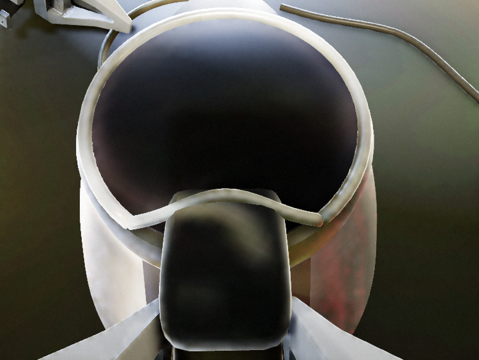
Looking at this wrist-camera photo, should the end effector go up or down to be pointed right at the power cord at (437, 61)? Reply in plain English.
Nudge it up.
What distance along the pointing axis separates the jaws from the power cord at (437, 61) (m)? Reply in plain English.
0.304 m in the pointing direction.
